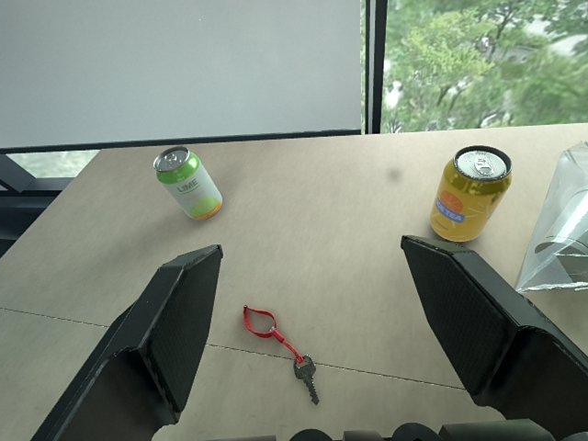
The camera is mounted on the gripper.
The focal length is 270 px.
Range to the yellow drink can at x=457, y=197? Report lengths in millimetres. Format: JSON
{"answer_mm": 293}
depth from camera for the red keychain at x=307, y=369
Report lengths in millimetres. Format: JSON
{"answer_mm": 300}
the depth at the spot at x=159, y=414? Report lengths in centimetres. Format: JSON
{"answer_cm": 6.5}
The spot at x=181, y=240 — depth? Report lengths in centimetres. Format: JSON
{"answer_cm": 45.7}
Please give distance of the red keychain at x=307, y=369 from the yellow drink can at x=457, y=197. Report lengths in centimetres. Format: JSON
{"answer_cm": 25.1}
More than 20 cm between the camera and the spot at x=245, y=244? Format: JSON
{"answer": true}
